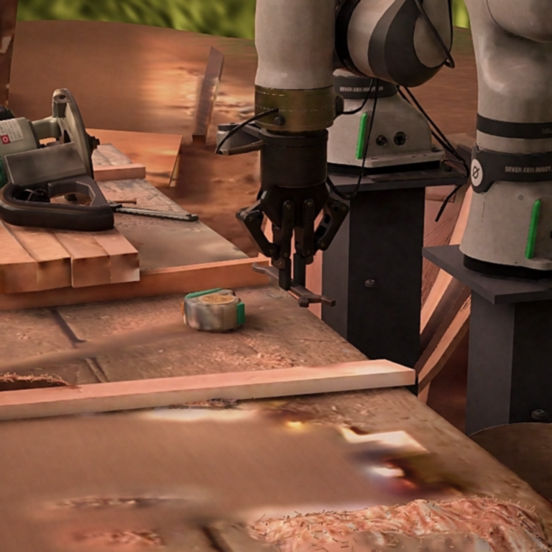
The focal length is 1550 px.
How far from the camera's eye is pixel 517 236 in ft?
6.38

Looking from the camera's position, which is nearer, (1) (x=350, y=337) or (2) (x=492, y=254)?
(2) (x=492, y=254)

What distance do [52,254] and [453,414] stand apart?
175.7 cm

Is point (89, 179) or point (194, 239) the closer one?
point (89, 179)

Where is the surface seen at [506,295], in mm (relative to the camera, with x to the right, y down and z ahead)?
(284, 23, 1914)

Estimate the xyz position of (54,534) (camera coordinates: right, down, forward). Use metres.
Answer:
(-0.182, 0.213, 1.281)

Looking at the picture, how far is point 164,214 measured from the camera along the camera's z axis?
2.28 m

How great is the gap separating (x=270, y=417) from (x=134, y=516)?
25.9cm

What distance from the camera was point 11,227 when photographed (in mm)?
1987

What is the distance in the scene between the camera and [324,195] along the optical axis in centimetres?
175.7

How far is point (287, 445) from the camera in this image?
4.823 feet

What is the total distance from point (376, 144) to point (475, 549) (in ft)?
4.43

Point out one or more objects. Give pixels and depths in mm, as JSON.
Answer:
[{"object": "grey wood router", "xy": [32, 192], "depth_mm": 1982}, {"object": "grey adjustable wrench", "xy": [116, 206], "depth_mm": 2307}, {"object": "long wood offcut", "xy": [132, 390], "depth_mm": 1556}, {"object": "dark open end wrench", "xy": [307, 298], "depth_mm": 1730}, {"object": "tape measure", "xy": [218, 310], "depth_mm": 1774}]

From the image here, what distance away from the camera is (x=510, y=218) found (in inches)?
76.65

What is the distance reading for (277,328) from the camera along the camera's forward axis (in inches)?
70.90

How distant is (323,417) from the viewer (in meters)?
1.54

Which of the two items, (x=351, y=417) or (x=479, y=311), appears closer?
(x=351, y=417)

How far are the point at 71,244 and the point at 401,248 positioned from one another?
0.82m
